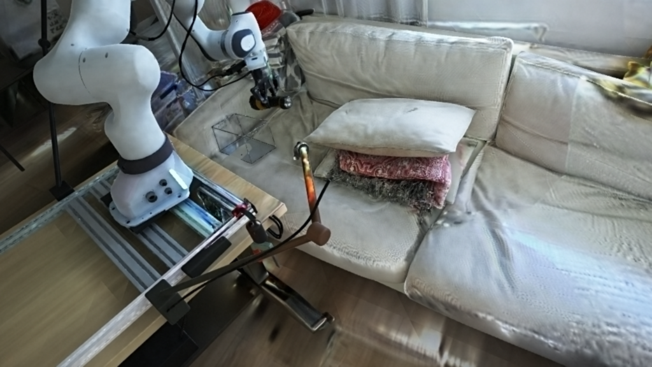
### Hey, which is nearer the camera, the red patterned folded blanket at <434, 179> or the clear box at <253, 133>?
The red patterned folded blanket

### camera to the cream pillow at <420, 137> distance pls
1.27 m

### How much distance separates the camera from point <165, 176>?
0.96 m

### Quick one: depth of point <420, 189>?
1.29 m

### Looking at this photo, is point <297, 76> farther from the camera than point <184, 148>?
Yep

